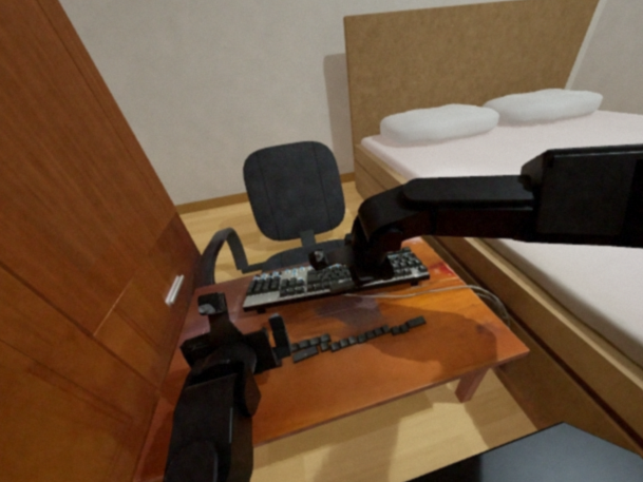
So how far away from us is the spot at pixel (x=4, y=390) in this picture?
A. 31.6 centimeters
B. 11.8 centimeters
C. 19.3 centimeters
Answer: A
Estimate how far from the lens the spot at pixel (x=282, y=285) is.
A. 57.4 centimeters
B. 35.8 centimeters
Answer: A
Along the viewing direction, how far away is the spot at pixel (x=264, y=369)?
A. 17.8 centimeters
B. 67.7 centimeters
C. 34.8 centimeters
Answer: C
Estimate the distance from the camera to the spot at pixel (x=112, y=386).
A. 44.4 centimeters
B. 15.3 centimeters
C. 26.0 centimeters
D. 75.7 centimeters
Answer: A
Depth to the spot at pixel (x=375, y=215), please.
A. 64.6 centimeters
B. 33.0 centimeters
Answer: B
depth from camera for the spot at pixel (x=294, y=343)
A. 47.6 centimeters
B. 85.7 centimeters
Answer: A
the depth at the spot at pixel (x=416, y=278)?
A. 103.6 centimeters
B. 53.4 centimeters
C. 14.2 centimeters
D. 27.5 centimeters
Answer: B
